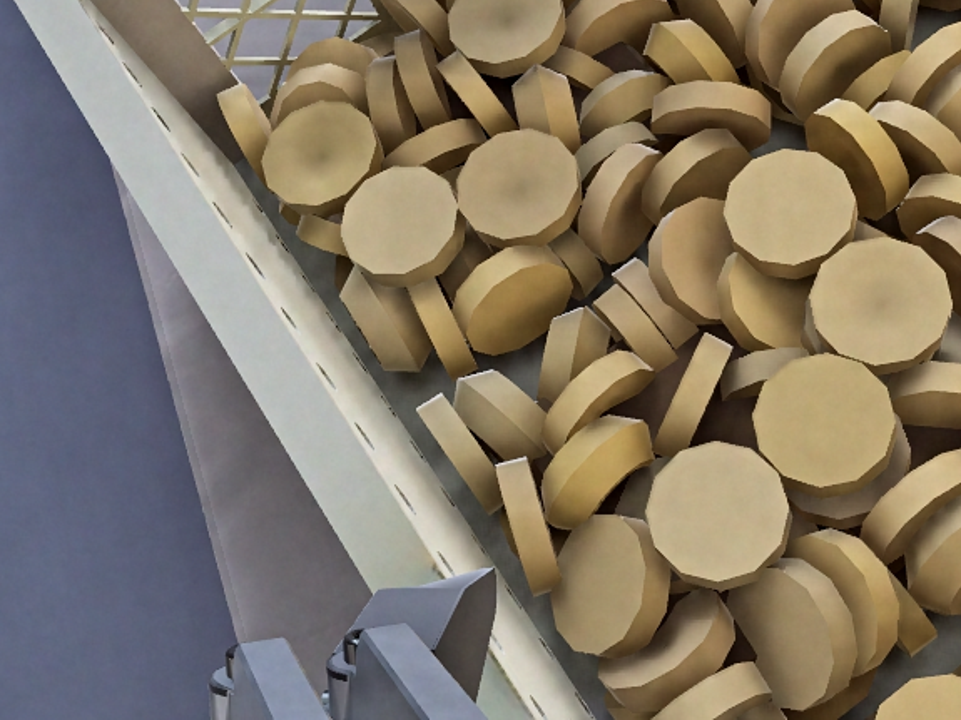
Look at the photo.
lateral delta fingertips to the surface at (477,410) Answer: Left 66 millimeters.
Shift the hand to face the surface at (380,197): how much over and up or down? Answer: Left 100 millimeters and up 52 millimeters.
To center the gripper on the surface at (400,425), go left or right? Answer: Left.
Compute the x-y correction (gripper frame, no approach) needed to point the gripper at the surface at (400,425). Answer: Left 96 millimeters and down 20 millimeters.
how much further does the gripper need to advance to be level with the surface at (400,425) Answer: Around 205 millimeters.
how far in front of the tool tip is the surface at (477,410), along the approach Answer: Around 169 millimeters.
